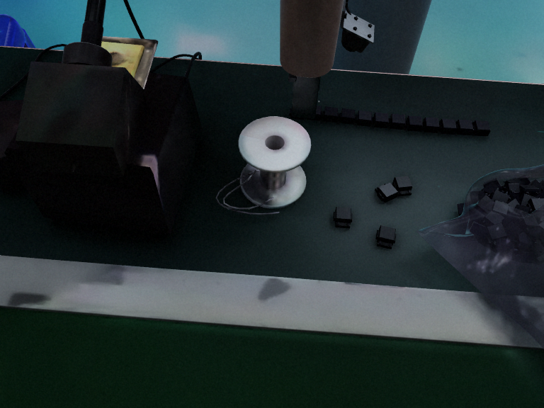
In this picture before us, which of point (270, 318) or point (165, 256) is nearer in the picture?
point (270, 318)

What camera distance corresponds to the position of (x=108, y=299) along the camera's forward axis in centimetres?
46.0

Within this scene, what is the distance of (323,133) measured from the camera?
58.8cm

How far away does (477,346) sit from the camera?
44.7 cm

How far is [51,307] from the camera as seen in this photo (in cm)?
45.4

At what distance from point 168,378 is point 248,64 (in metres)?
0.395

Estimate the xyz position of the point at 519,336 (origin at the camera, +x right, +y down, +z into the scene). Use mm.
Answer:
(215, 115, 449)

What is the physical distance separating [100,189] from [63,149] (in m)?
0.069

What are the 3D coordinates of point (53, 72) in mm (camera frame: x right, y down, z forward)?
(-167, -100, 395)

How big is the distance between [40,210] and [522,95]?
0.562m

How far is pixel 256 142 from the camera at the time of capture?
496 mm

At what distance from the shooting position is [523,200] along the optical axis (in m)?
0.505

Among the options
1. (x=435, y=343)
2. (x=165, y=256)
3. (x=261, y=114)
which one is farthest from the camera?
(x=261, y=114)

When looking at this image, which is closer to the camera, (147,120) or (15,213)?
(147,120)

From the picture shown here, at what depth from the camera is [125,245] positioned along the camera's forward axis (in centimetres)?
49.8

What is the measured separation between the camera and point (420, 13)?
881 millimetres

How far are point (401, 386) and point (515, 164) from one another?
0.947 ft
